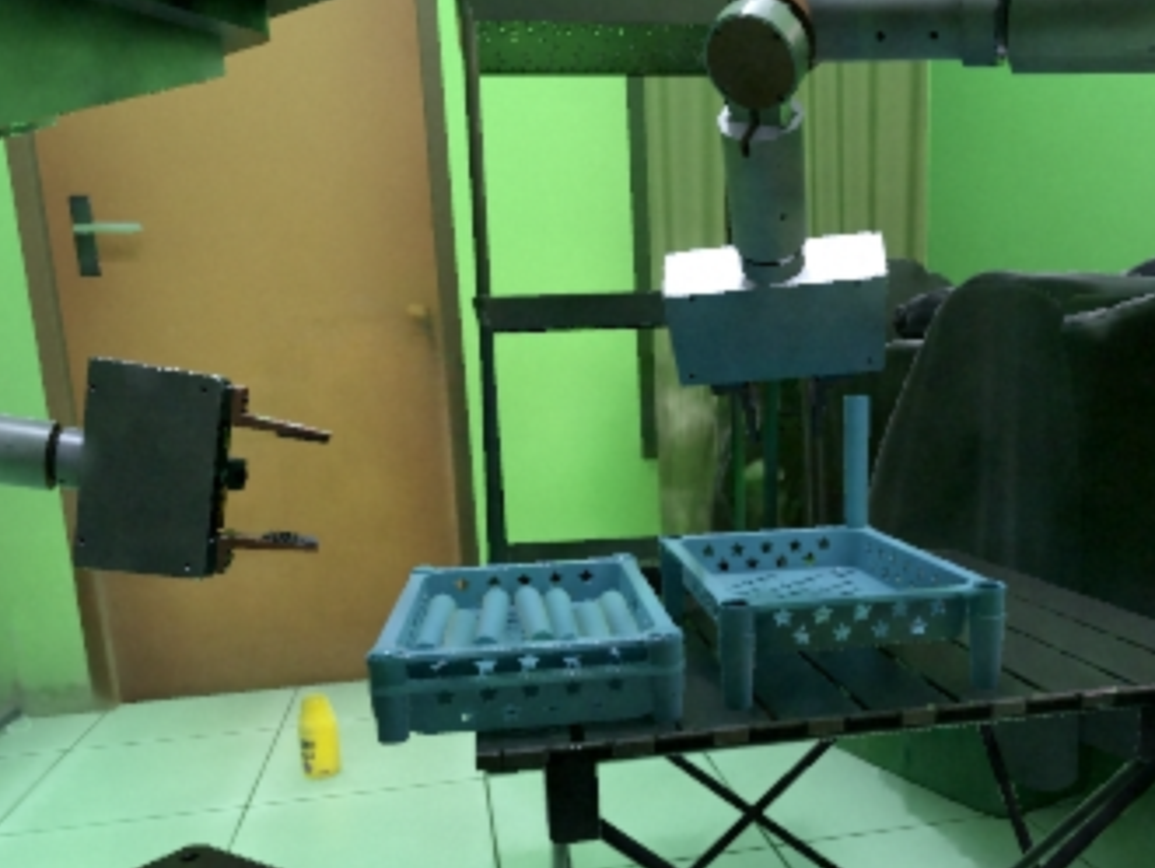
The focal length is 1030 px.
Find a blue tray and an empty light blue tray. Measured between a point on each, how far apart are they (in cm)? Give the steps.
Blue tray: at (428, 719), depth: about 61.9 cm
Empty light blue tray: at (764, 610), depth: about 63.3 cm
Gap across the image: about 21.4 cm
Depth gap = 63.3 - 61.9 = 1.4 cm
Total distance = sqrt(gap across the image^2 + depth gap^2) = sqrt(21.4^2 + 1.4^2) = 21.4 cm
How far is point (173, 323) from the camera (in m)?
2.190
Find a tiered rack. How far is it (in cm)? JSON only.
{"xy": [656, 61], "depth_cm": 98.5}
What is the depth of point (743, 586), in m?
0.848
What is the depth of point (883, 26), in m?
0.533
